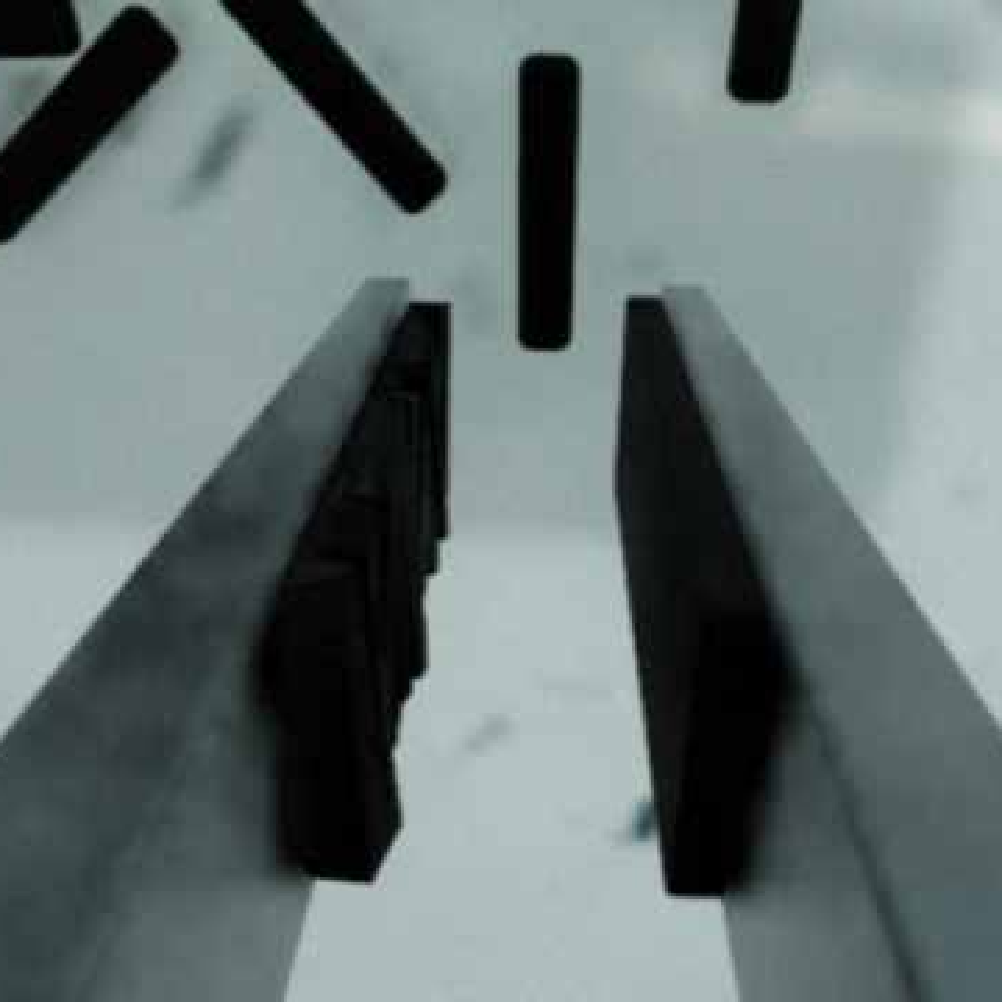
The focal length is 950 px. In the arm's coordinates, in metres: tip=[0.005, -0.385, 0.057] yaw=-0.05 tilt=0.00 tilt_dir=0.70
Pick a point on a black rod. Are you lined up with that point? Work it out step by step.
Black rod: pixel (549, 276)
Spot straight below the gripper: (534, 355)
Error right in the picture ≈ 0.001 m
Error up in the picture ≈ 0.009 m
Picture right, in the arm's axes = (cos(yaw), sin(yaw)) = (cos(-0.05), sin(-0.05)) = (0.999, -0.050)
Picture up, in the arm's axes = (-sin(yaw), cos(yaw)) = (0.050, 0.999)
Move = error right * picture right + error up * picture up = 0.001 * (0.999, -0.050) + 0.009 * (0.050, 0.999) = (0.001, 0.009) m
Goal = tip + move = (0.005, -0.385) + (0.001, 0.009) = (0.006, -0.376) m
Distance to move = sqrt(0.001^2 + 0.009^2) = 0.009 m
Lined up (within 0.02 m)? 0.009 < 0.02, so yes
